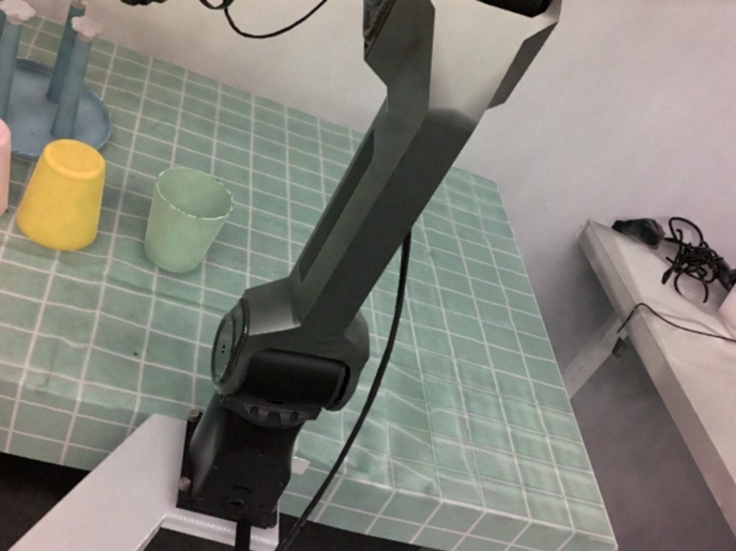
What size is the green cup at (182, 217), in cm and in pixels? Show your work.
Physical size ≈ 10.3 cm
Endpoints: (158, 267), (205, 173)
Apparent size = √((205 − 158)² + (267 − 173)²) = 105 px
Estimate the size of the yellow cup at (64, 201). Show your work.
Physical size ≈ 10.2 cm
Endpoints: (46, 247), (88, 145)
Apparent size = √((88 − 46)² + (247 − 145)²) = 110 px
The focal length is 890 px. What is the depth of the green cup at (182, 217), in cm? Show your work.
Depth = focal length × physical size / apparent size = 890 × 10.3 / 105 = 87.3 cm
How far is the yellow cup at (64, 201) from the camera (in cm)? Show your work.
Depth = focal length × physical size / apparent size = 890 × 10.2 / 110 = 82.5 cm
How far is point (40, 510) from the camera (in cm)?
147.7
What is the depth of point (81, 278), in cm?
81.7
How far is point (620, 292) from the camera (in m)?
1.24
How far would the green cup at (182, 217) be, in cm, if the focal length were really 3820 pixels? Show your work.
Depth = focal length × physical size / apparent size = 3820 × 10.3 / 105 = 374.7 cm
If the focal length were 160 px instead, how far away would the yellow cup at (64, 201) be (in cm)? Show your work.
Depth = focal length × physical size / apparent size = 160 × 10.2 / 110 = 14.8 cm
